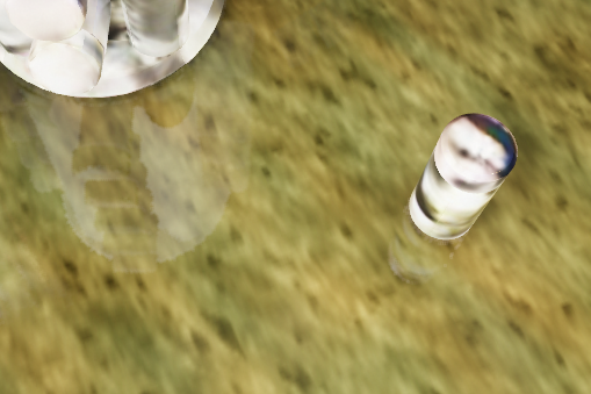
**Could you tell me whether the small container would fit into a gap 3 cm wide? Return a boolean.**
False

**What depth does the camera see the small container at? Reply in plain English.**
Estimated at 46.6 cm.

